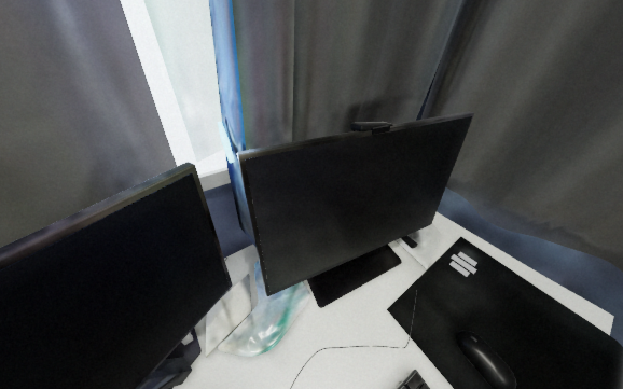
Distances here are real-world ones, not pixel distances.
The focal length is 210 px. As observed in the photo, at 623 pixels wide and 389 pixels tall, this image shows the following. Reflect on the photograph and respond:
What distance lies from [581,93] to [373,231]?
564 millimetres

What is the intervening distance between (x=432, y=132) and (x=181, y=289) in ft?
1.88

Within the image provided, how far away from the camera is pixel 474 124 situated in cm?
68.7

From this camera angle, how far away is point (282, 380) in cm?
42.5

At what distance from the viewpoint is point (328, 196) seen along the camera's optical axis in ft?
1.35

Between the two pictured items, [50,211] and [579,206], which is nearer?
[50,211]

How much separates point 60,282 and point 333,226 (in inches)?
15.66

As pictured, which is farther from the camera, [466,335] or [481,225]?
[481,225]

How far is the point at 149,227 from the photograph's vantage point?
0.785ft

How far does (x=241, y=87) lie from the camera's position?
0.29m

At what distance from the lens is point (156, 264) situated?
26.6cm

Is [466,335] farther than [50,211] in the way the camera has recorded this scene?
Yes

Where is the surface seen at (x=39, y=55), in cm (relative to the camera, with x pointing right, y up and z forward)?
(-26.2, 13.4, 18.6)

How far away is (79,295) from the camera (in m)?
0.20

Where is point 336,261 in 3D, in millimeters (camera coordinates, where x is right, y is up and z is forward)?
(61, -171, 536)

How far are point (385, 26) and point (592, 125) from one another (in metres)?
0.52

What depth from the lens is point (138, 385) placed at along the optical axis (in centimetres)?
31.6
